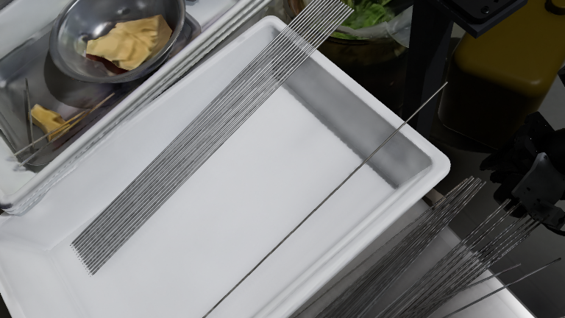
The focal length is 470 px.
* **depth separation the point at (6, 280) to the point at (424, 127):** 47cm
* **true distance the point at (314, 96) to the point at (532, 129):** 28cm
* **the point at (402, 286) / the point at (187, 191) distance:** 25cm
* **distance from camera to the point at (314, 96):** 53cm
